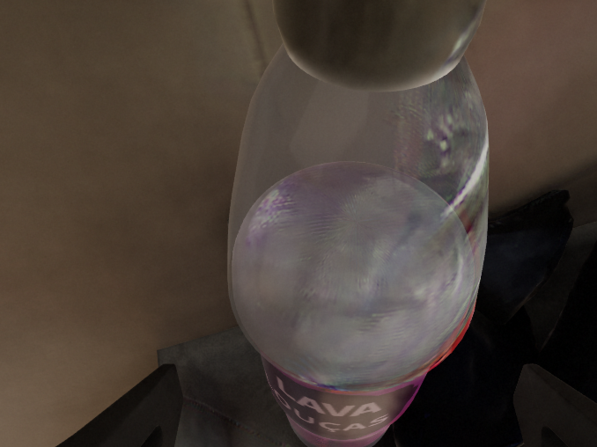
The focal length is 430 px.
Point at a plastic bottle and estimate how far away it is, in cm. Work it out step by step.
Location: (335, 322)
Opposite edges: (228, 245), (483, 261)
Apparent size = √((483 - 228)² + (261 - 245)²) = 256 px
Real size ≈ 5.0 cm
Distance = focal length × real size / apparent size = 430 × 5.0 / 256 = 8.4 cm
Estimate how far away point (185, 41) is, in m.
0.096
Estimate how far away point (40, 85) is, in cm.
9.6
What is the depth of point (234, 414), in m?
0.235
